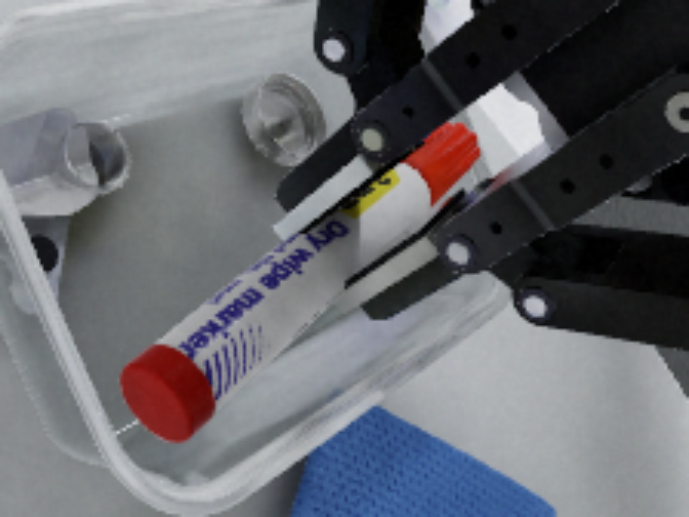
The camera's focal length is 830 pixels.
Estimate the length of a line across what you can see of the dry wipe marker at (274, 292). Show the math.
True span ≈ 1.8 cm
Edges: (251, 268), (307, 327)
Span in the image = √((307 - 251)² + (327 - 268)²) = 81 px
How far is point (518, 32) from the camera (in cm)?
12.1
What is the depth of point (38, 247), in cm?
20.2
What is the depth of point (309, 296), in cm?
17.7
